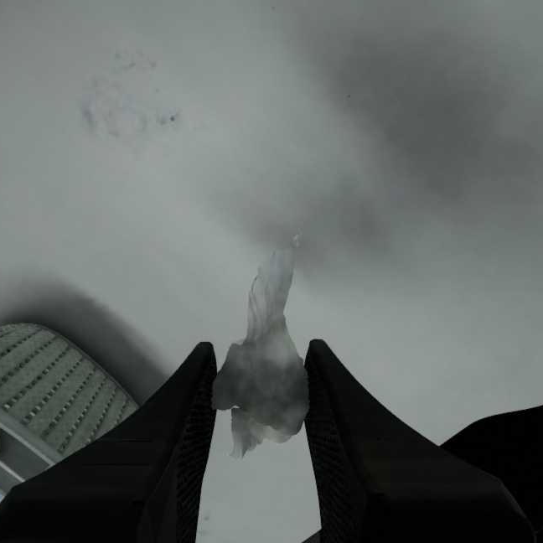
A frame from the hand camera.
Operator: Please report the distance between the lens and point <269, 414>. Reply in plain English.
Robot: Estimated at 0.108 metres.
Operator: Between point <514, 138> and point <352, 407>, which is at greater depth? Reply in plain English.
Robot: Point <514, 138>.
Operator: depth of point <174, 41>
Reply in plain English.
Robot: Roughly 0.183 metres from the viewpoint.
Operator: How far is point <116, 275> away from point <352, 407>? Reply in plain English.
Robot: About 0.187 metres.
Operator: At what distance from the camera does point <116, 275> appear? Reply in plain English.
Robot: It's about 0.226 metres away.
